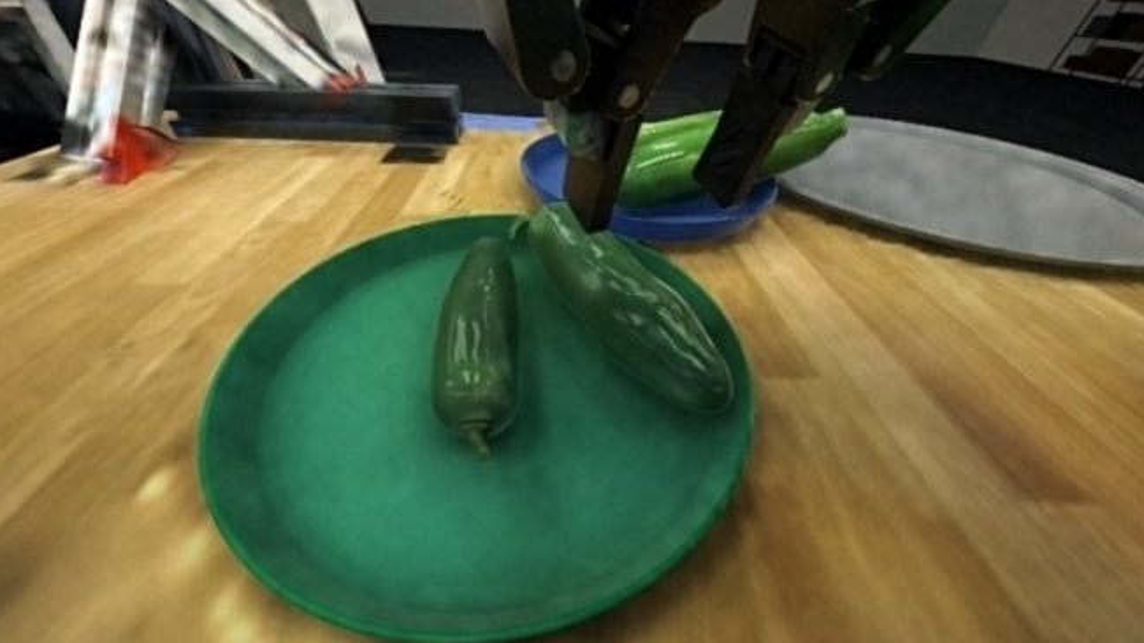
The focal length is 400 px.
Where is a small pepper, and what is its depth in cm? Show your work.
Pixel: (457, 361)
Edges: (432, 347), (519, 350)
Size in the image = sqrt((519 - 432)^2 + (350 - 347)^2) = 87 px
True size ≈ 2.9 cm
Depth = focal length * true size / size in the image = 400 * 2.9 / 87 = 13.3 cm
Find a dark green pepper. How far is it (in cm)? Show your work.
Pixel: (580, 274)
Edges: (594, 339), (656, 277)
Size in the image = sqrt((656 - 594)^2 + (339 - 277)^2) = 88 px
True size ≈ 3.5 cm
Depth = focal length * true size / size in the image = 400 * 3.5 / 88 = 15.9 cm
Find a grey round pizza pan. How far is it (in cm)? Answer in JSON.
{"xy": [1004, 178], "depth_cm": 36.3}
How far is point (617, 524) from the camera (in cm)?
11.6
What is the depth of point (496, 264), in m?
0.167
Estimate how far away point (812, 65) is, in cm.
10.2
